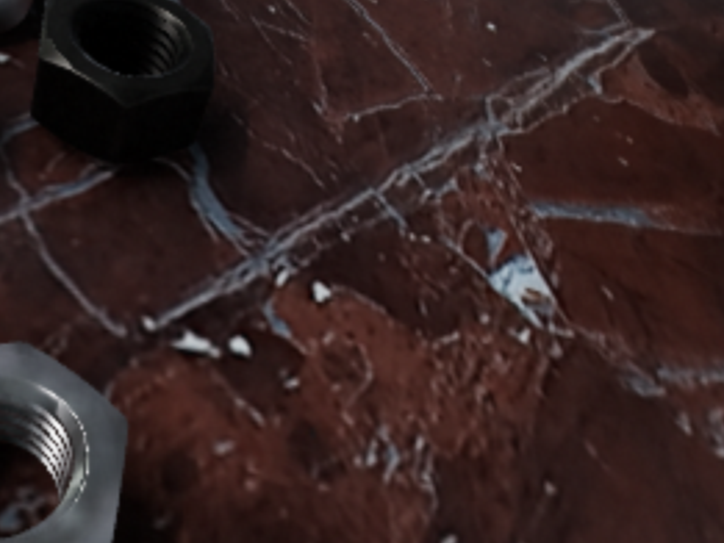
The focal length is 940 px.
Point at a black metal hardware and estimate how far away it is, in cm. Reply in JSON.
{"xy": [134, 29], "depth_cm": 13.5}
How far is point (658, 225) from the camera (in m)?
0.156
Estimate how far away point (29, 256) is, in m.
0.116
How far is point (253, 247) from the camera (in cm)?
12.8
